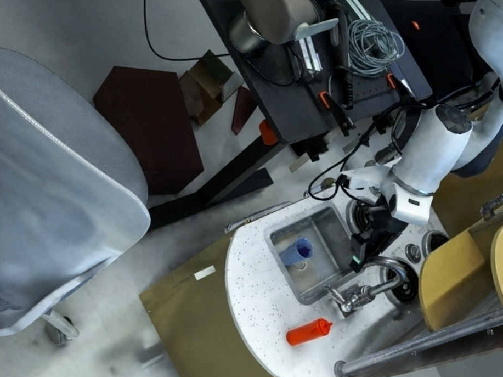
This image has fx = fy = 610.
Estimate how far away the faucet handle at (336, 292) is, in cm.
128.8
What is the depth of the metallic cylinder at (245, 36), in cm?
123.3
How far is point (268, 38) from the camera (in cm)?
117.8
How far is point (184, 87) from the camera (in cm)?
197.1
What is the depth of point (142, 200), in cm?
128.1
